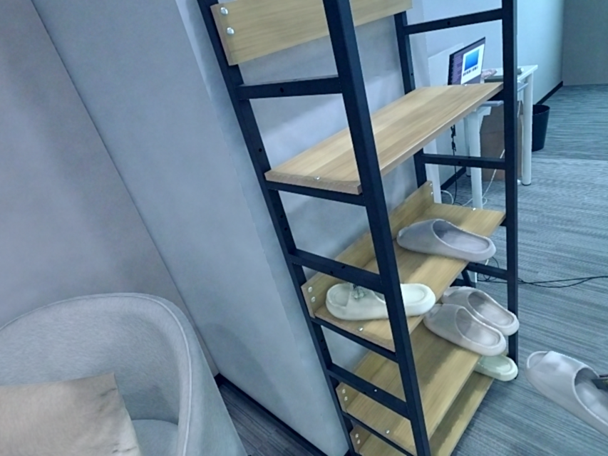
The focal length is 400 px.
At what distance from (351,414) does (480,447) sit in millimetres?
474

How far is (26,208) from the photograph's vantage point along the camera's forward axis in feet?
3.888

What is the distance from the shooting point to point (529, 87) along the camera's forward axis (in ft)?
7.512

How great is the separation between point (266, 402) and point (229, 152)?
1.047 metres

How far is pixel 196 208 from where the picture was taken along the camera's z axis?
1.047 m

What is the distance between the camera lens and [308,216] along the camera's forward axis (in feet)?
3.220

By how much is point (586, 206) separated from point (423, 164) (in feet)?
5.237

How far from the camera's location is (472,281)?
1864 mm

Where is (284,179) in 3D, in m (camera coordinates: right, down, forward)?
(-0.037, -0.091, 0.762)

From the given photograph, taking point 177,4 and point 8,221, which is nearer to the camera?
point 177,4

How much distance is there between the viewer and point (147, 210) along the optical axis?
1.333 metres

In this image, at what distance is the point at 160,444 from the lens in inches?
41.73

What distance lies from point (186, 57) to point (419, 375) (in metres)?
1.025

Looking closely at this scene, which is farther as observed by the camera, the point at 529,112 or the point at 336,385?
the point at 529,112

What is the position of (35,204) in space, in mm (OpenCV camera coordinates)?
(-768, -67, 1198)

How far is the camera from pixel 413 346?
1270mm

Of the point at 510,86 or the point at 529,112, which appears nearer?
the point at 510,86
